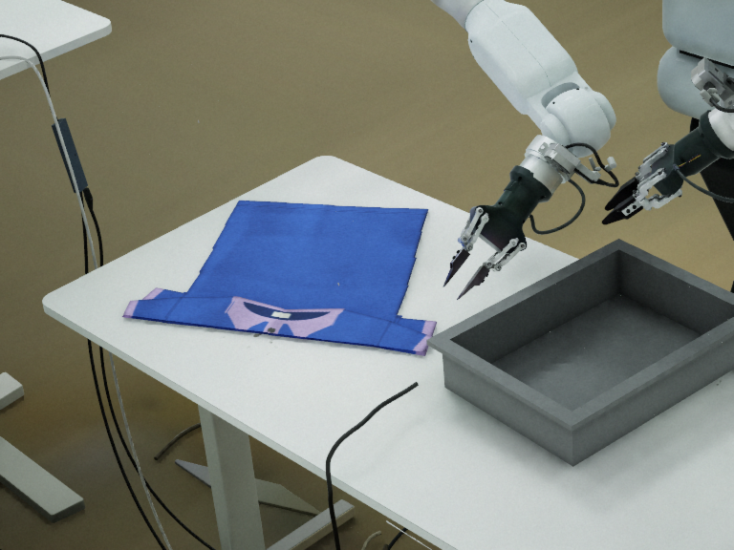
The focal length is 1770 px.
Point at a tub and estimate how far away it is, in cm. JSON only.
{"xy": [515, 347], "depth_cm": 245.4}
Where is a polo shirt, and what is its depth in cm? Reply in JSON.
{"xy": [279, 261], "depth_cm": 271.7}
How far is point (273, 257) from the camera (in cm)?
272.8
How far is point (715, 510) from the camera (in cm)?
213.8
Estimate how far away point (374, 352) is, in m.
2.490
